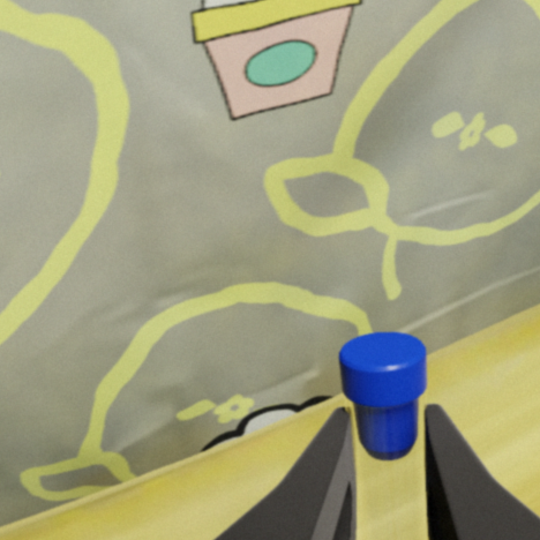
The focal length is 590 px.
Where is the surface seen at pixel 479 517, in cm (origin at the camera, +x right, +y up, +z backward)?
(2.5, -3.0, -6.3)

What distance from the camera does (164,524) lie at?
0.34m

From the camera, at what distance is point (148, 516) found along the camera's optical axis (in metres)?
0.34

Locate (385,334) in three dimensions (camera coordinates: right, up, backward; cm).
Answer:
(2.2, -1.2, -10.9)

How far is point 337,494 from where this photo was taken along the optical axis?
3.31 inches

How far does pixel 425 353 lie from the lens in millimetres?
100

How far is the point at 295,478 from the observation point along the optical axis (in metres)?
0.08

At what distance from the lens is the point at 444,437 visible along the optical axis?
8.9 cm

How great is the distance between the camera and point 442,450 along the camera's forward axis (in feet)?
0.28

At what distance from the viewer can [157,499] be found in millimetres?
348

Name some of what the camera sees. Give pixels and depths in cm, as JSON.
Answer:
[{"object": "clear test tube", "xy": [383, 456], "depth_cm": 10.2}]
